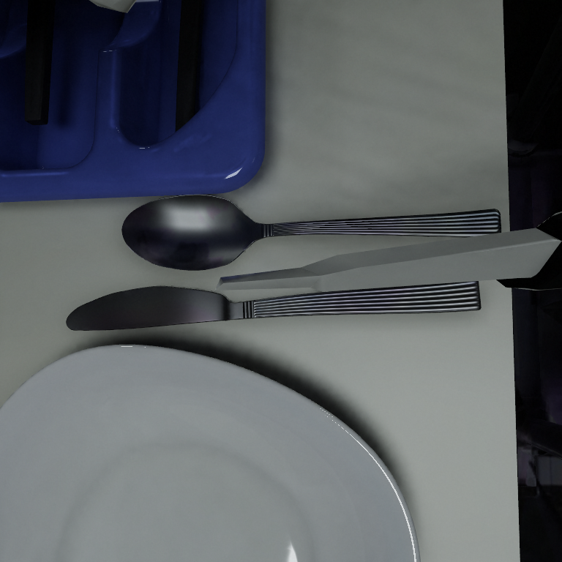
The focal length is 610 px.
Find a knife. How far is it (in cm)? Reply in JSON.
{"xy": [174, 298], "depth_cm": 30.9}
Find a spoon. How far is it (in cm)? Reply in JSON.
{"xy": [192, 232], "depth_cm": 31.4}
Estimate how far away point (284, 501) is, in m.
0.286
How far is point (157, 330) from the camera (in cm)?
31.2
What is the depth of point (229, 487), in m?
0.291
